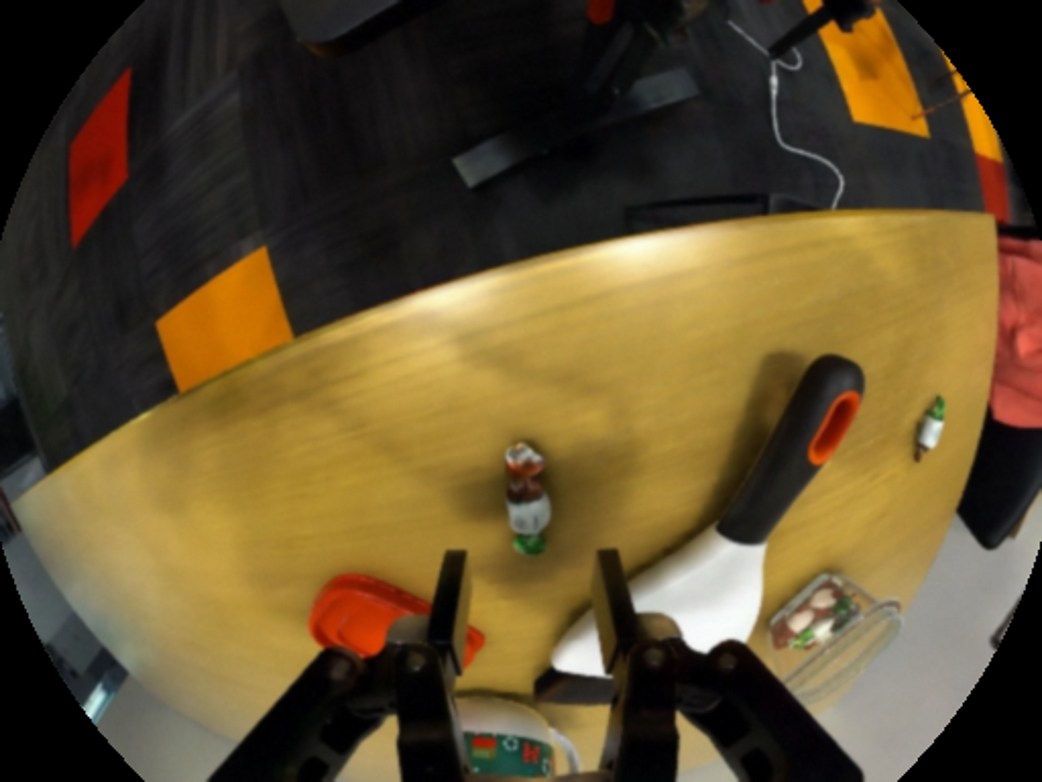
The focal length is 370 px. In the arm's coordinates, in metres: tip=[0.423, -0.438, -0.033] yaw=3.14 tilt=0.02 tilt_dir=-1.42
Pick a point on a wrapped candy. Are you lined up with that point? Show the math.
Wrapped candy: pixel (528, 516)
Going straight down, the gripper lands at: (529, 500)
Gap right in the image ≈ -0.001 m
Gap up in the image ≈ -0.008 m
Image right, in the arm's axes = (cos(yaw), sin(yaw)) = (cos(3.14), sin(3.14)) = (-1.000, 0.002)
Image up, in the arm's axes = (-sin(yaw), cos(yaw)) = (-0.002, -1.000)
Move = gap right * image right + gap up * image up = -0.001 * (-1.000, 0.002) + (-0.008) * (-0.002, -1.000) = (0.001, 0.008) m
Target = tip + move = (0.423, -0.438) + (0.001, 0.008) = (0.424, -0.430) m
Length of the move = sqrt(0.001^2 + 0.008^2) = 0.008 m
Lined up (within 0.02 m)? 0.008 < 0.02, so yes
